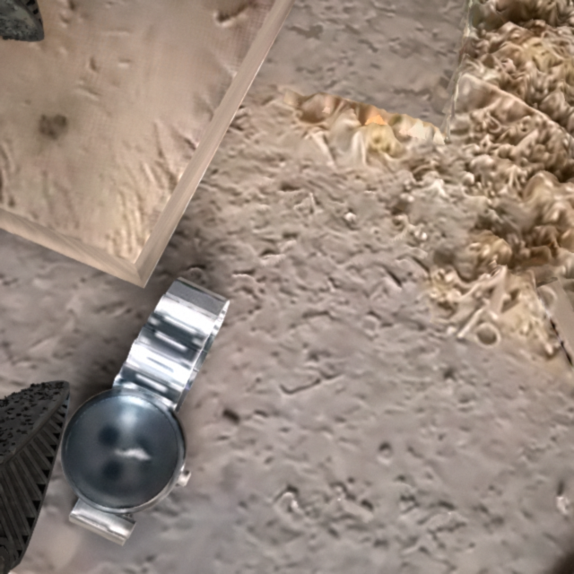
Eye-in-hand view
Q: Give the depth of the surface at <125, 543> relative to the camera. Report lengths in cm.
A: 22.3 centimeters.
Q: Range to the surface at <313, 269> (cm)?
A: 26.0 centimeters.
Q: Is the distance from the camera to the surface at <80, 474> greater than the distance to the surface at <312, 376>?
A: No.
Q: Next: depth of the surface at <463, 32> minus depth of the surface at <127, 160>. Report lengths in cm.
A: 7.4 centimeters.
Q: Taking depth into account, what's the distance between the wristwatch at pixel <120, 450> and the surface at <463, 32> (cm)?
A: 24.6 centimeters.
Q: Compute the depth of the wristwatch at pixel <120, 450> in camera coordinates. Report lengths in cm.
A: 21.6 centimeters.
Q: If I drew a straight line from the surface at <80, 474> to the surface at <127, 160>, how long would it be (cm)?
A: 11.3 centimeters.
